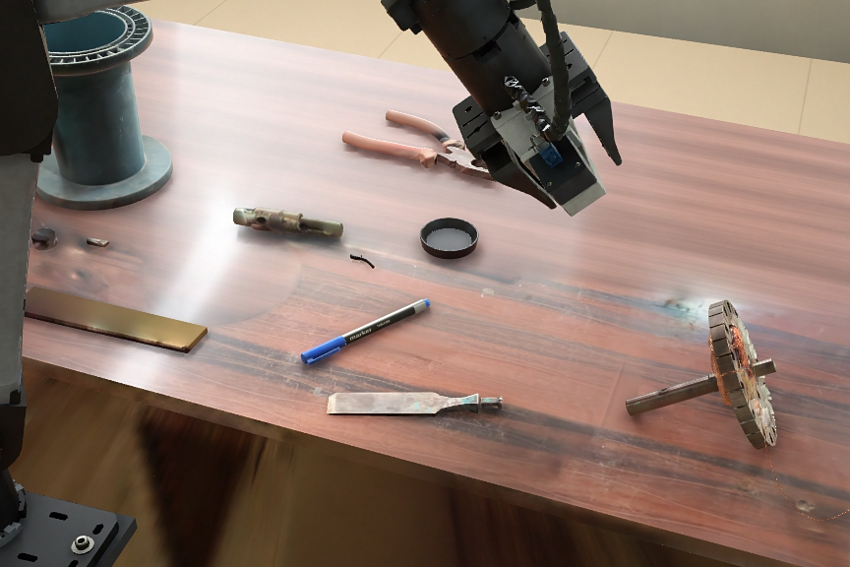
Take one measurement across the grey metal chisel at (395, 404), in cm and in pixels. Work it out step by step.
True size ≈ 13.1 cm
Opposite edges: (327, 404), (477, 404)
Size in pixels = 477 − 327 = 150 px
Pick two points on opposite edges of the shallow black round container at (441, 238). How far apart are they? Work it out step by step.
True size ≈ 6.0 cm
Opposite edges: (420, 238), (477, 238)
Size in pixels = 477 − 420 = 57 px
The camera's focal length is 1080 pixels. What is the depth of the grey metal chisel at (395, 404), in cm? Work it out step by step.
Depth = focal length × true size ÷ size in pixels = 1080 × 13.1 ÷ 150 = 94.3 cm
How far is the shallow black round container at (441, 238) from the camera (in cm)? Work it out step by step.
Depth = focal length × true size ÷ size in pixels = 1080 × 6.0 ÷ 57 = 113.7 cm
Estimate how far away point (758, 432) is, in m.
0.859
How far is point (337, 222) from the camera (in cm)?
113.3
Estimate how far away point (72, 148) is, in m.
1.151
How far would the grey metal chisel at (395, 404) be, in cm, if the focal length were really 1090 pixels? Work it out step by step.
Depth = focal length × true size ÷ size in pixels = 1090 × 13.1 ÷ 150 = 95.2 cm
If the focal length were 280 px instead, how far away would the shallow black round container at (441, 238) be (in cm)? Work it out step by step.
Depth = focal length × true size ÷ size in pixels = 280 × 6.0 ÷ 57 = 29.5 cm
